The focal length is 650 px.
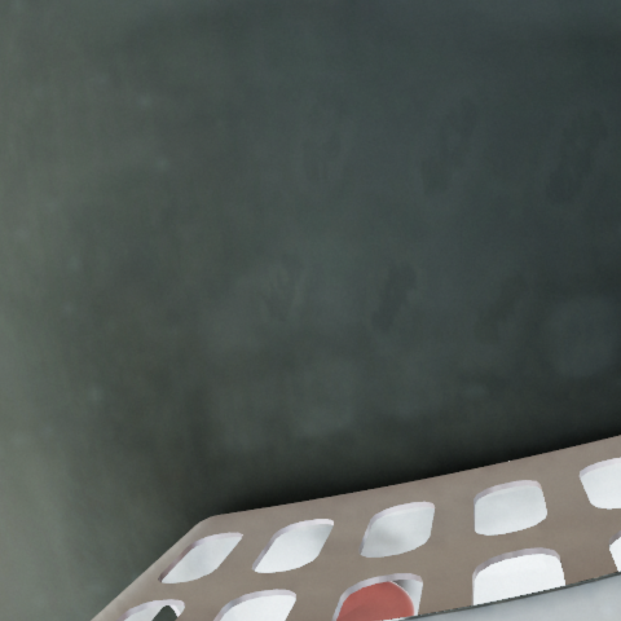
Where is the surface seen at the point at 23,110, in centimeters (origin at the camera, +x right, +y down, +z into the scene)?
(-8.5, -6.0, 17.4)

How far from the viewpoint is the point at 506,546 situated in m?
0.112

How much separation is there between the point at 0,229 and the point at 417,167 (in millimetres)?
125

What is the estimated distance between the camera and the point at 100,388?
18.8 centimetres

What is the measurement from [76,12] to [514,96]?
0.400 feet

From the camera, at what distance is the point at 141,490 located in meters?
0.194

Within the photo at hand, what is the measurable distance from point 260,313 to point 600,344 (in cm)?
9.0

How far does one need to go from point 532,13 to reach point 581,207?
5.0cm

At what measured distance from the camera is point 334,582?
11.8 centimetres

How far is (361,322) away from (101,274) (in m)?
0.076

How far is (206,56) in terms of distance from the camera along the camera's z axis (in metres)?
0.160

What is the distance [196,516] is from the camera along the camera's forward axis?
0.191 m

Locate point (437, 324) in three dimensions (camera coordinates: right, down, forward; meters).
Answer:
(0.032, 0.003, 0.163)

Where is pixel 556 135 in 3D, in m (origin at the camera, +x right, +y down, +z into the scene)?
(0.059, -0.044, 0.146)

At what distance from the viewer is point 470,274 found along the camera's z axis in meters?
0.159

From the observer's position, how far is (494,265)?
15.7 cm

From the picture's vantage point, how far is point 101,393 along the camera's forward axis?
189 millimetres
